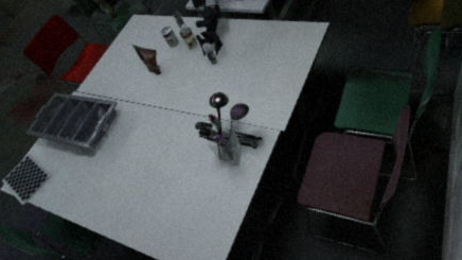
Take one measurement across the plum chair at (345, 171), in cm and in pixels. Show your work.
Real size ≈ 47.7 cm
Opposite edges: (307, 164), (400, 181)
Size in pixels = √((400 - 307)² + (181 - 164)²) = 95 px
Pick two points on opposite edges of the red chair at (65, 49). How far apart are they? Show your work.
Real size ≈ 47.0 cm
Opposite edges: (46, 74), (78, 33)
Size in pixels = √((78 - 46)² + (74 - 33)²) = 52 px
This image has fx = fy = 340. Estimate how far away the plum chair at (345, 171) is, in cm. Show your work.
Distance from the camera = focal length × real size / size in pixels = 340 × 47.7 / 95 = 170.7 cm
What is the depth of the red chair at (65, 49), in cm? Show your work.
Distance from the camera = focal length × real size / size in pixels = 340 × 47.0 / 52 = 307.3 cm
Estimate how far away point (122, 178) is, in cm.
177.3
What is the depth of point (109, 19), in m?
3.156
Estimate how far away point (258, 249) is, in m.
1.960
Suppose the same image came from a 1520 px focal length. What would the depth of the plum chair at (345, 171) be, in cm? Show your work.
Distance from the camera = focal length × real size / size in pixels = 1520 × 47.7 / 95 = 763.2 cm
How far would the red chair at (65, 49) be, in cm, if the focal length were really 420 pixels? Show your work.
Distance from the camera = focal length × real size / size in pixels = 420 × 47.0 / 52 = 379.6 cm
